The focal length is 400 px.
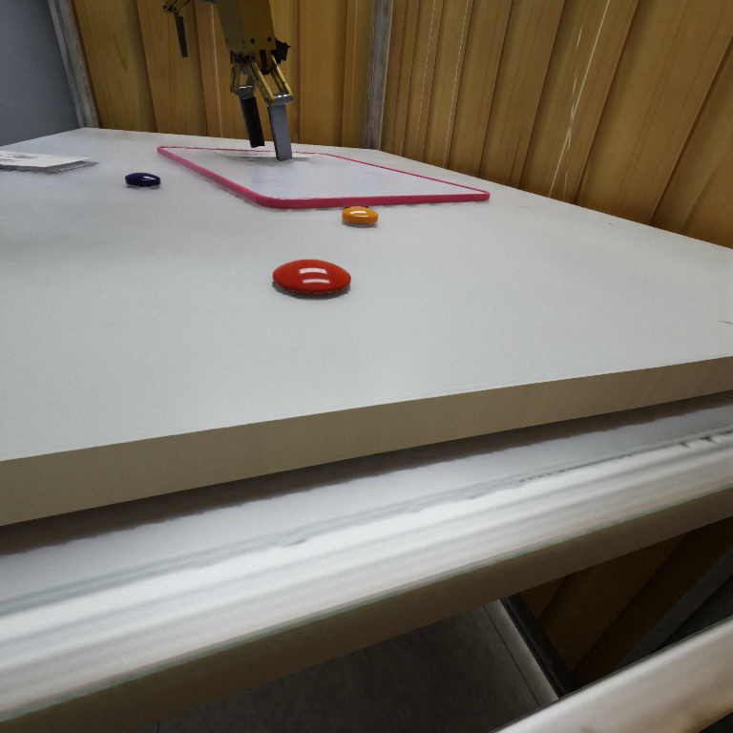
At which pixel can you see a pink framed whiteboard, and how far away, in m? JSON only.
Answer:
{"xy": [333, 179], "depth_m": 0.470}

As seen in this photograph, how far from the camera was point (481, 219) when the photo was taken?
1.261 feet

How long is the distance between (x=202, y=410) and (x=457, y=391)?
78mm

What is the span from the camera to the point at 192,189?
1.255 ft

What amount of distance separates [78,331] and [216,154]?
0.561 meters

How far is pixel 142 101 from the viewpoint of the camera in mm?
950

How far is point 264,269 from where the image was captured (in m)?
0.211

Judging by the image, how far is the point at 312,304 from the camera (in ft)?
0.583

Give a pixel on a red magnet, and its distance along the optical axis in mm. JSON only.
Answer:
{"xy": [303, 274], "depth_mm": 186}

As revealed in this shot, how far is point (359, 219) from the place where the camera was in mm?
309

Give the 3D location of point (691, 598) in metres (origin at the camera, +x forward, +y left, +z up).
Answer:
(0.400, -0.329, -0.235)

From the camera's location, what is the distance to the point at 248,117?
0.619 meters

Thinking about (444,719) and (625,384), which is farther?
(444,719)

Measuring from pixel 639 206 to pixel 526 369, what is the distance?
44.1 centimetres

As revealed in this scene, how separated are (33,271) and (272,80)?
1.075 meters

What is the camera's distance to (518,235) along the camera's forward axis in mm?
337

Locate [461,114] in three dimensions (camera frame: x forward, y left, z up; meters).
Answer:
(0.744, -0.179, 0.475)

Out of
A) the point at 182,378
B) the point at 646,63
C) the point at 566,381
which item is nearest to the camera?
the point at 182,378

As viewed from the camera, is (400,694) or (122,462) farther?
(400,694)
